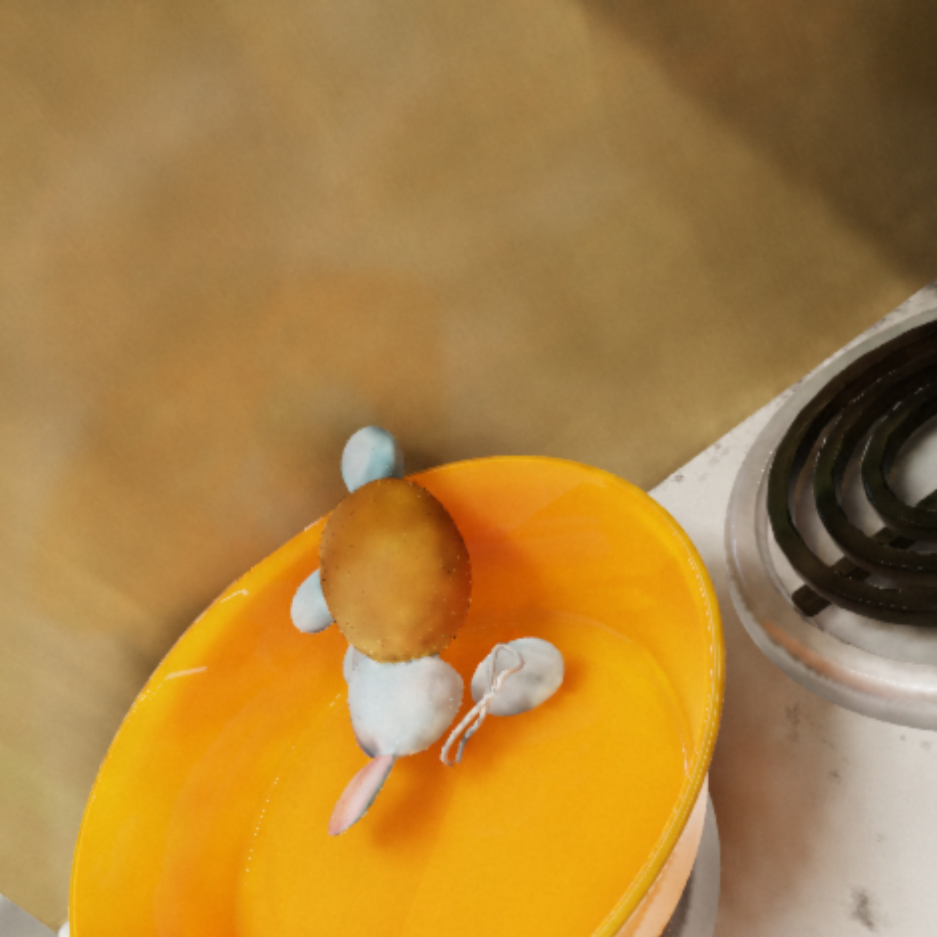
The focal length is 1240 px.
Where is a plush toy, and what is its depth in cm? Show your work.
Location: (400, 585)
Edges: (361, 817), (396, 440)
Span in pixels = √((396 − 361)² + (817 − 440)²) = 379 px
True span ≈ 9.1 cm
Depth = focal length × true span ÷ span in pixels = 1240 × 9.1 ÷ 379 = 29.8 cm
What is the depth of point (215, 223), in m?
0.288
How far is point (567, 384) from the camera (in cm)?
33.8
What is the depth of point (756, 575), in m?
0.308
